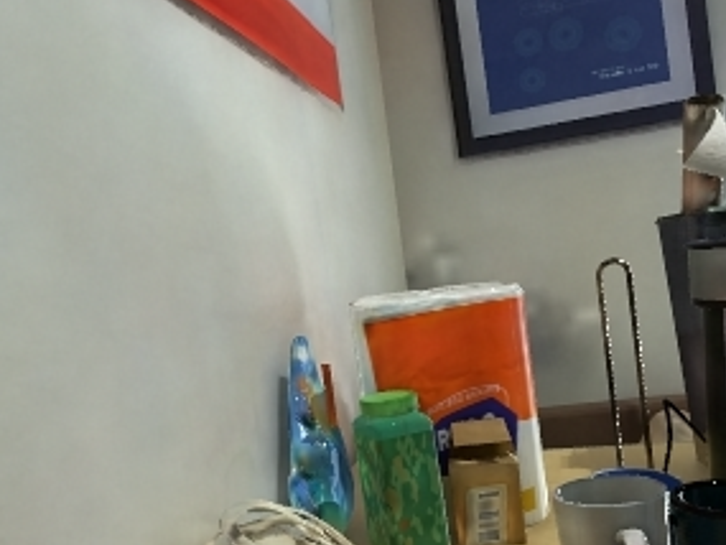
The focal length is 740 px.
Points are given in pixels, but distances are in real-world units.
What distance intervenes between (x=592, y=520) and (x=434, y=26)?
5.544 feet

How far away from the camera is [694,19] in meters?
1.882

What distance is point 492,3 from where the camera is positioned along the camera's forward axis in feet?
6.560

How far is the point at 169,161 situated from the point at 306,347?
0.334 meters

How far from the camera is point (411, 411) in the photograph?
82.5cm

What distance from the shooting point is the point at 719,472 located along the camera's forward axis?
33.11 inches

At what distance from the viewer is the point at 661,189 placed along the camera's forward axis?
1.923m

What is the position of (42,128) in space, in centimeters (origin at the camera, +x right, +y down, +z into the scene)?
(-25.4, -11.2, 58.4)

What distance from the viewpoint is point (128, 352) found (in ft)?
2.159

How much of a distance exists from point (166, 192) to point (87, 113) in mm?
139

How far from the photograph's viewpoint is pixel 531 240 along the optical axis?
1.997 meters

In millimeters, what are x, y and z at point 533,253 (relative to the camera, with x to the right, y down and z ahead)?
(451, -45, 1996)

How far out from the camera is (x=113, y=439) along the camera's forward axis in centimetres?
61.6
